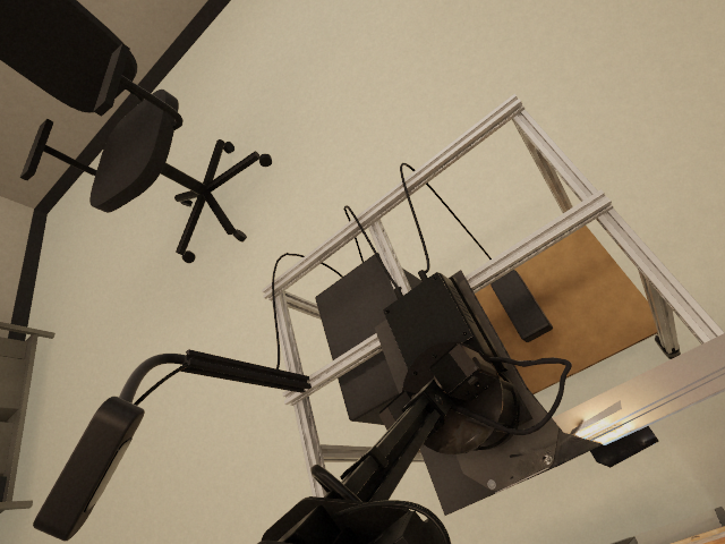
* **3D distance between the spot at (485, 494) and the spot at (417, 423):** 8.8 inches
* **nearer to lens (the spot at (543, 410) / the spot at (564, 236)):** The spot at (543, 410)
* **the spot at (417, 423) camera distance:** 12.2 inches
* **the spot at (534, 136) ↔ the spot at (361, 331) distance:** 15.8 inches
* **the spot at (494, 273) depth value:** 21.8 inches
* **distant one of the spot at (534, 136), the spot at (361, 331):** The spot at (361, 331)
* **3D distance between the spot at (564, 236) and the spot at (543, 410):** 8.4 inches
